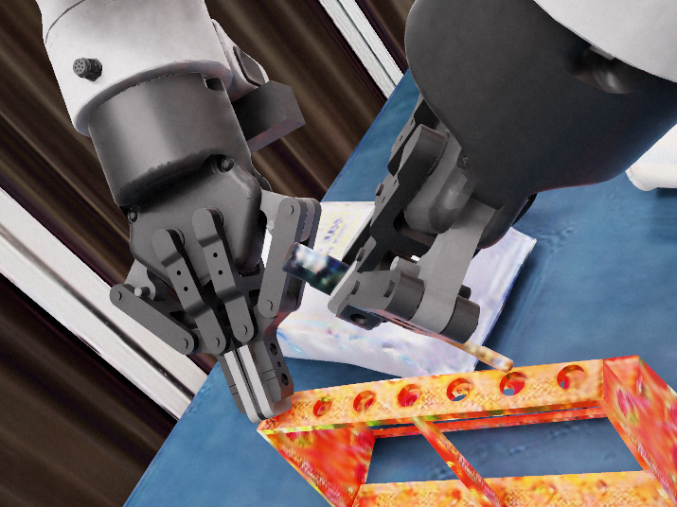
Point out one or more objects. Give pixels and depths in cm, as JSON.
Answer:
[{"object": "small black screwdriver", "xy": [300, 257], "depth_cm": 31.6}, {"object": "orange rack", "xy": [337, 421], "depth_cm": 39.1}]

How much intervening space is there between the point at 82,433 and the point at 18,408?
0.060 m

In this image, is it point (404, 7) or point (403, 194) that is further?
point (404, 7)

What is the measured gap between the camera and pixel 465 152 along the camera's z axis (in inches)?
8.12

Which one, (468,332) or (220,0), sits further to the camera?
(220,0)

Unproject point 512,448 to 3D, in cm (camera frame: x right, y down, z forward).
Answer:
(9.2, 10.3, 43.5)

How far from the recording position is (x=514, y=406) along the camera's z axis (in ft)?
1.108

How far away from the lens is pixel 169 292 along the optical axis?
71.4 cm

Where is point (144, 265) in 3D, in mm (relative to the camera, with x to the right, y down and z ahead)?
(-102, 6, 426)

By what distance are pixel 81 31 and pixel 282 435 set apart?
22.9cm

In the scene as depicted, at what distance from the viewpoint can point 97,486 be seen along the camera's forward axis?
676 millimetres

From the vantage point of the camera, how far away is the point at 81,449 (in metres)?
0.661

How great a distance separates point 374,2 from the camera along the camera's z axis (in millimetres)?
1032

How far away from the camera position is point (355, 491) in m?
0.469

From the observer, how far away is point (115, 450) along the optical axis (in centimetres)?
68.1

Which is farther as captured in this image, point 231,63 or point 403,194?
point 231,63

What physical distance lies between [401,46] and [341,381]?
2.107ft

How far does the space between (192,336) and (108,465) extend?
1.050 feet
